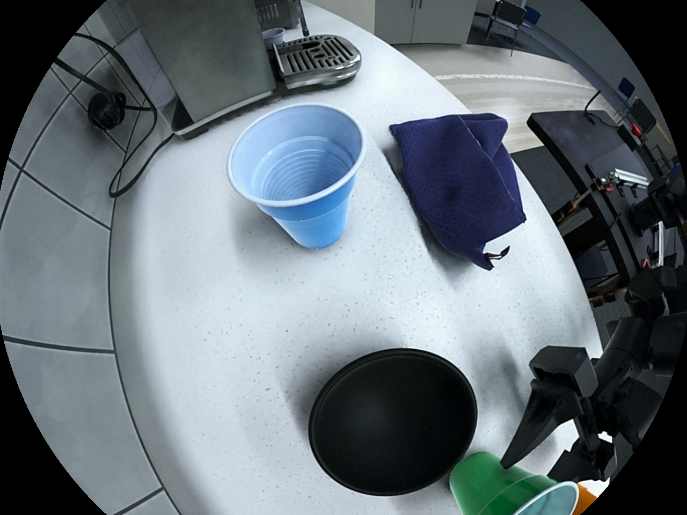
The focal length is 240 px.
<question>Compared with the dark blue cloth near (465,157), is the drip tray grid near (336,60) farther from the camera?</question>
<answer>yes</answer>
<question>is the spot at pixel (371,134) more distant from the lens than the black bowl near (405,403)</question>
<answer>yes</answer>
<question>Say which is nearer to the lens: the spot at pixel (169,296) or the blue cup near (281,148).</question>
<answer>the blue cup near (281,148)</answer>
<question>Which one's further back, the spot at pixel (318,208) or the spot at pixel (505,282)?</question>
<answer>the spot at pixel (505,282)</answer>
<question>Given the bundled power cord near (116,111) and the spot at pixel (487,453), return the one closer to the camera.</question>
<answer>the spot at pixel (487,453)</answer>
